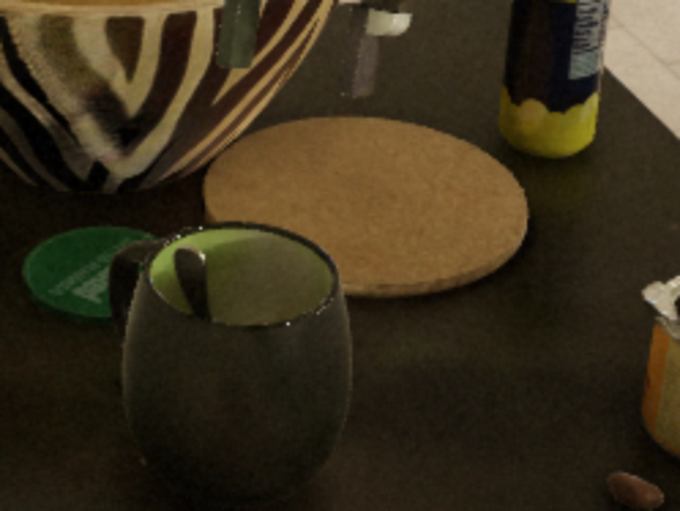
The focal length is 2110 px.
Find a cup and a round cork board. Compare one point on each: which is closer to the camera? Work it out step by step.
Cup: pixel (255, 367), depth: about 89.9 cm
Round cork board: pixel (427, 236), depth: about 115.5 cm
Comparison: 89.9 < 115.5
Closer: cup
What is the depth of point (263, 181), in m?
1.202
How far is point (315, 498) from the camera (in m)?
0.967
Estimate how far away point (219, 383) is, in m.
0.902
